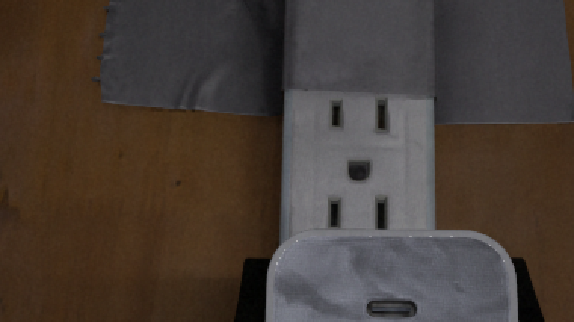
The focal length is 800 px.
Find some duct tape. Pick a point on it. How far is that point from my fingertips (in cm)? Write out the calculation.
Where the fingertips would meet: at (384, 293), depth ≈ 16.0 cm
Duct tape: at (410, 23), depth ≈ 22.8 cm
Ahead = object depth - fingertip depth = 22.8 - 16.0 = 6.8 cm
Right of the fingertips ≈ 1.1 cm
Down from the fingertips ≈ -6.7 cm
Straight-line distance = √(ahead² + right² + down²) = √(6.8² + 1.1² + (-6.7)²) = 9.6 cm
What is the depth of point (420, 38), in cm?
22.7
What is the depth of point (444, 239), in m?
0.136
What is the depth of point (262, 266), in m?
0.149
